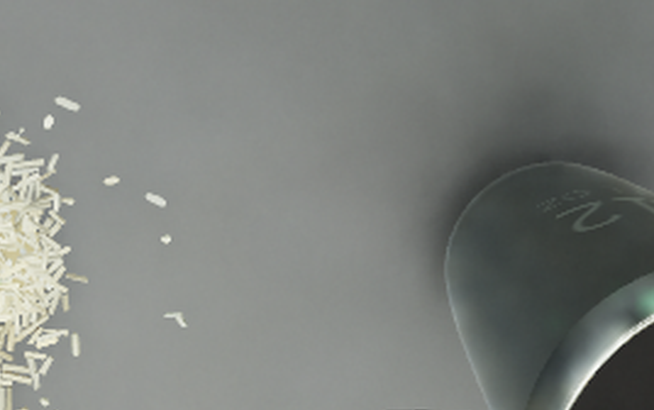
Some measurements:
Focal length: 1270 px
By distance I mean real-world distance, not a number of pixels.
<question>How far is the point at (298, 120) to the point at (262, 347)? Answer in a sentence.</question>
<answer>It comes to 2.6 inches.</answer>
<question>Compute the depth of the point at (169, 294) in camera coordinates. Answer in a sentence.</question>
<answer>I'd say 14.0 inches.</answer>
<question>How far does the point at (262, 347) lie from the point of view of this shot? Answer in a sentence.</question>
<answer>I'd say 14.2 inches.</answer>
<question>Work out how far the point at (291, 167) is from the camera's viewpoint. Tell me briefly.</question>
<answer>13.8 inches.</answer>
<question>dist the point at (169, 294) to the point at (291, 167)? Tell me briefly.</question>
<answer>Looks like 2.0 inches.</answer>
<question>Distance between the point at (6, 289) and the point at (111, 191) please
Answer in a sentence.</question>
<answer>The distance is about 1.6 inches.</answer>
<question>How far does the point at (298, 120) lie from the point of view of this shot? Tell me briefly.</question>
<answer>13.7 inches.</answer>
